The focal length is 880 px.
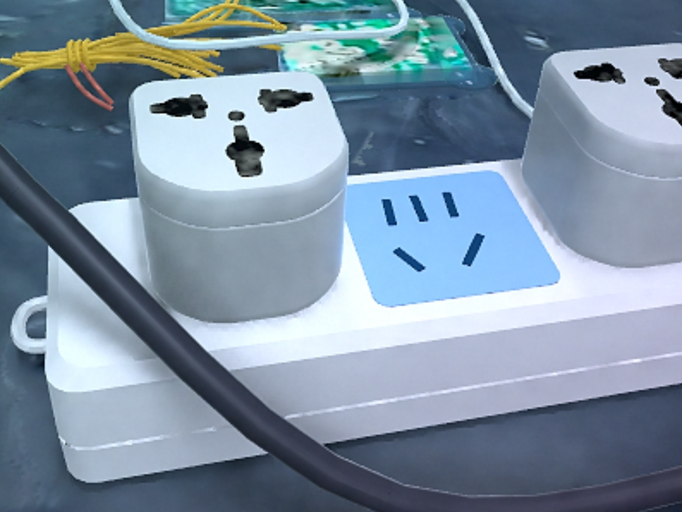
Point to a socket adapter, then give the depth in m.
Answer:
(203,141), 0.147 m

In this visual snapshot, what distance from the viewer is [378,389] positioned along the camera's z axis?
0.167 meters

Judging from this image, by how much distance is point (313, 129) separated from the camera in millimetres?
151

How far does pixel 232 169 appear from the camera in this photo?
14.2 cm

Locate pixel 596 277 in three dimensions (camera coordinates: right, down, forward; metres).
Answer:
(0.050, 0.004, 0.171)

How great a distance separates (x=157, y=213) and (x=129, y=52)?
0.132 m

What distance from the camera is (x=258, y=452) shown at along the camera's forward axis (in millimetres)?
171

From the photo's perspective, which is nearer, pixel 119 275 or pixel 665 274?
pixel 119 275

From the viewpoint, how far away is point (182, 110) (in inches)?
6.02

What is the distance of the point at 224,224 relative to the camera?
14.1 centimetres

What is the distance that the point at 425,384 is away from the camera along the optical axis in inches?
6.64

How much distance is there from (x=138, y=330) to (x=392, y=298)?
0.048 meters

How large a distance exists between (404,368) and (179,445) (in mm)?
44

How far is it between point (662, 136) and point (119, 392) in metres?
0.105

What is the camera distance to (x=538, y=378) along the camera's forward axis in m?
0.176

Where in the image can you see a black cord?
(555, 504)

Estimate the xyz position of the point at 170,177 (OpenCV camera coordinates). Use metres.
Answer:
(-0.027, -0.012, 0.139)

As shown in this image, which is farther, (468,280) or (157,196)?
(468,280)
